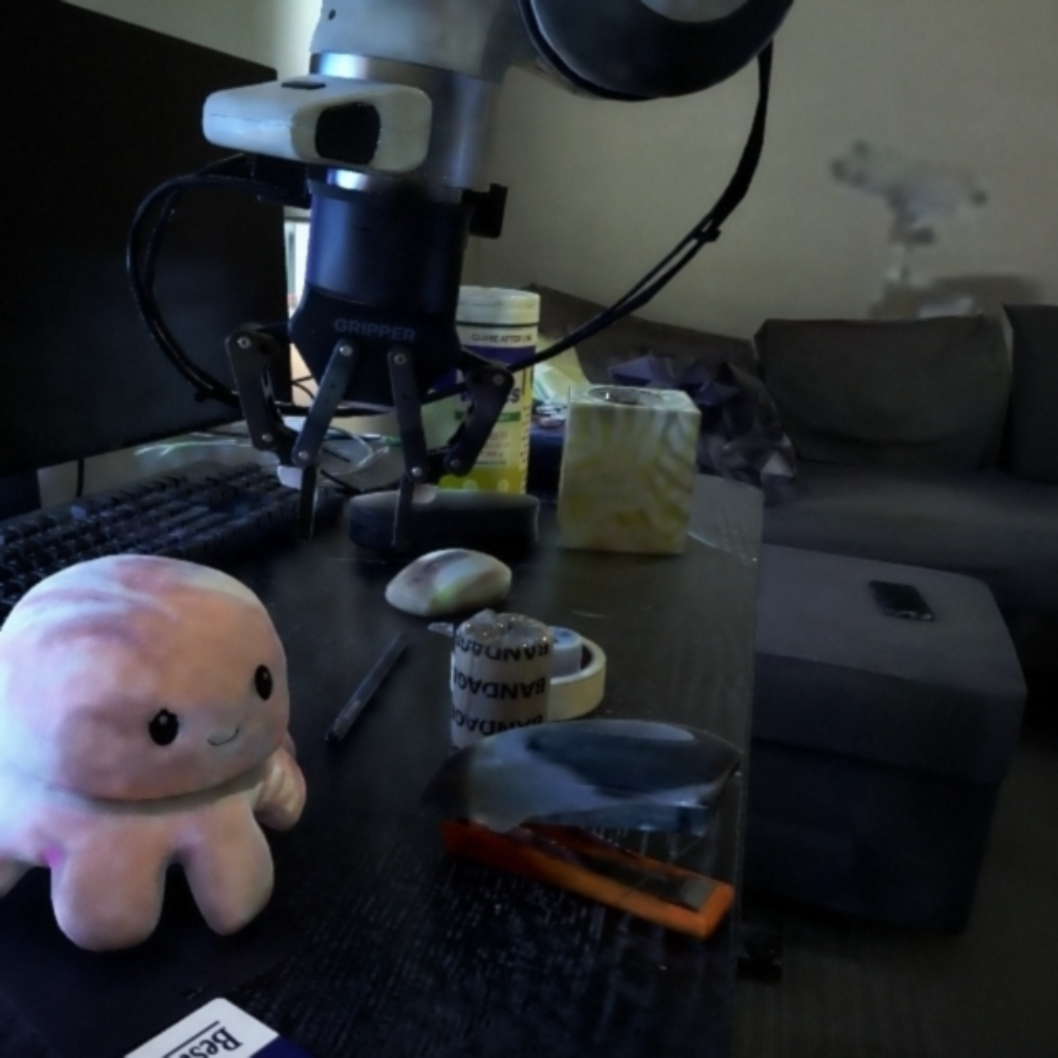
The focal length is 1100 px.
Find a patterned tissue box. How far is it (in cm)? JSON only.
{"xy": [612, 500], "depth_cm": 95.5}
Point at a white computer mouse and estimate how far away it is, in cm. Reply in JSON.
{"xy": [415, 584], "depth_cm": 78.8}
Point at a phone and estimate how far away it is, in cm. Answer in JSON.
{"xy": [900, 594], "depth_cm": 182.9}
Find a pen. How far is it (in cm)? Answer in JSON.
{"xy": [331, 741], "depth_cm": 58.2}
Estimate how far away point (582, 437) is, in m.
0.938
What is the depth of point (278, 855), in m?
0.486
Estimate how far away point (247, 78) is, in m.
0.957
